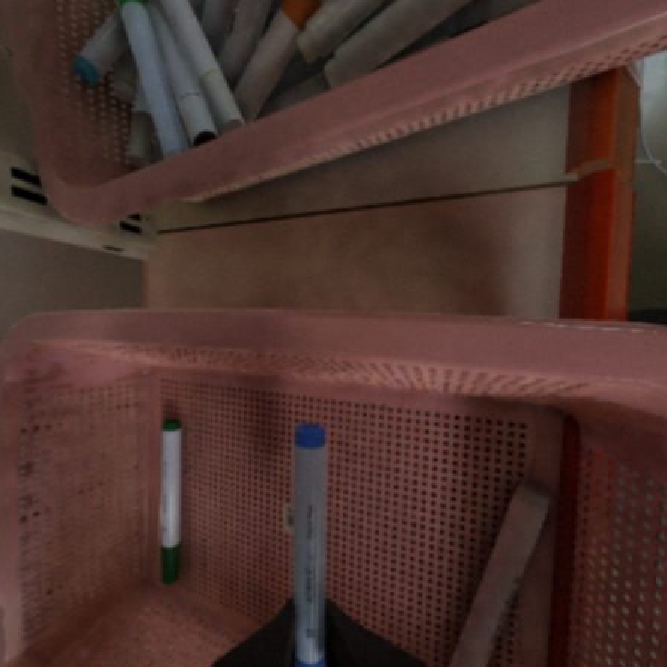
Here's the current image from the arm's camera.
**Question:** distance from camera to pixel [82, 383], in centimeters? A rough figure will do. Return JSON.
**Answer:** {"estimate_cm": 21}

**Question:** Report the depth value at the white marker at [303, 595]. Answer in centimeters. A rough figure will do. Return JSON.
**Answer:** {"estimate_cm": 13}

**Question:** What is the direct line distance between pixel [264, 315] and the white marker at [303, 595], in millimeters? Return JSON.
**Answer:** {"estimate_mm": 115}

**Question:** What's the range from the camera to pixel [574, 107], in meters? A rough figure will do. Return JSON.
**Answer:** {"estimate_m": 0.17}

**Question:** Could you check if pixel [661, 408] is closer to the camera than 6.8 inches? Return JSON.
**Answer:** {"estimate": true}

